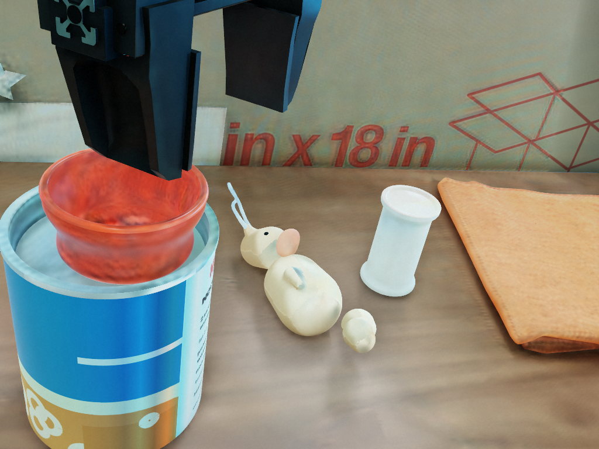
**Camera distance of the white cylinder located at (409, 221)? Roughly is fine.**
0.27 meters

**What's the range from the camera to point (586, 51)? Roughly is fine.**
0.41 meters

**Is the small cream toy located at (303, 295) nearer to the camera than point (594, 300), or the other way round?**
The small cream toy located at (303, 295)

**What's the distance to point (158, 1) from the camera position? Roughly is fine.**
0.12 meters

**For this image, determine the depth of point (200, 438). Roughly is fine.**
0.22 meters

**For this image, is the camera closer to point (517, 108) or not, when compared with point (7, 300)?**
No

